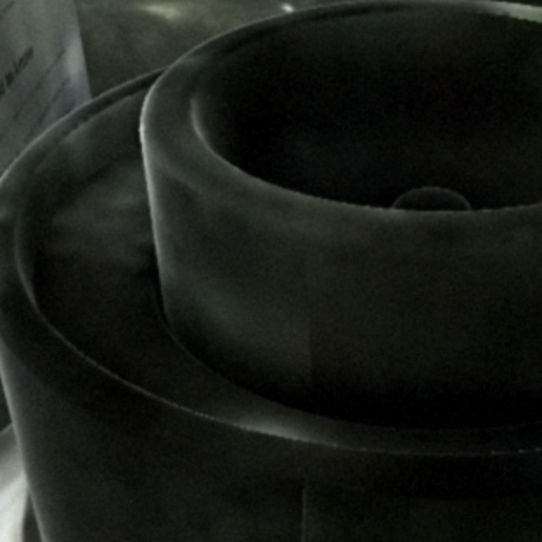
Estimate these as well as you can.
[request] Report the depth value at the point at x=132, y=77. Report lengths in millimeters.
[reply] ~523mm.
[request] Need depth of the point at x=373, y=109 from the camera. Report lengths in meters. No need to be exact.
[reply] ~0.14m.
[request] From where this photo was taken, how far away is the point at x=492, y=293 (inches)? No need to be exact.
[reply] ~4in.
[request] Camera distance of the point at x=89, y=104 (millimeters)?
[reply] ~146mm.
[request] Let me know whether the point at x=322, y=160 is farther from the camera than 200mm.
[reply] No.
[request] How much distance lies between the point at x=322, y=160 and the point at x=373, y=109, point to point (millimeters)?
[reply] ~11mm.
